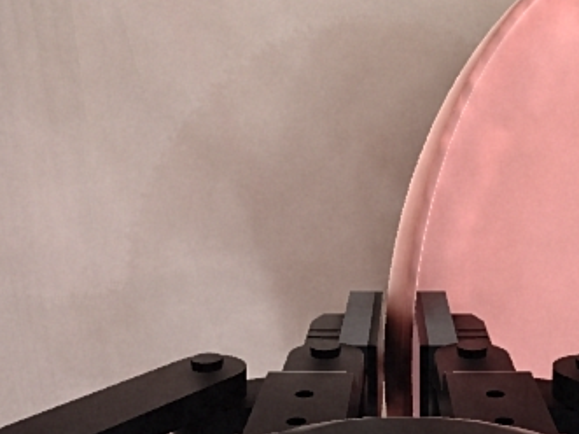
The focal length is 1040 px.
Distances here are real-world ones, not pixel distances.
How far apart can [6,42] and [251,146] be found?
0.199 feet

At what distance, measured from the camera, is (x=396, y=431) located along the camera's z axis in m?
0.075

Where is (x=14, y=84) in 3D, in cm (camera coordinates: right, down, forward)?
(-5.7, -2.8, 22.5)

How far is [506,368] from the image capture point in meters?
0.159

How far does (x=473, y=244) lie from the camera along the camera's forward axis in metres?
0.233

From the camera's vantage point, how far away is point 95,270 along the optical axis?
0.765 ft

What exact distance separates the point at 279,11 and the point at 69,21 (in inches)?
2.08

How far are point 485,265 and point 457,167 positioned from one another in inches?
0.97

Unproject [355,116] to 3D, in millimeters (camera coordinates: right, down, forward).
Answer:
(17, -26, 268)

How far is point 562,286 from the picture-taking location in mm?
248

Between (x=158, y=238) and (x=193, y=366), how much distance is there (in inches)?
3.20

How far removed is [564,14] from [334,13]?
0.059 m

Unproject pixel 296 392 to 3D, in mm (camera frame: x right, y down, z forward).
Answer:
(1, 23, 139)

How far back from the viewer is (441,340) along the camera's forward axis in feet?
0.578

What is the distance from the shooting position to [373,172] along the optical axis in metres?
0.271

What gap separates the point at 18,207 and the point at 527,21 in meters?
0.117

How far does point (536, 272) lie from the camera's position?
0.243 m

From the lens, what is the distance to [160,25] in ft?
0.792
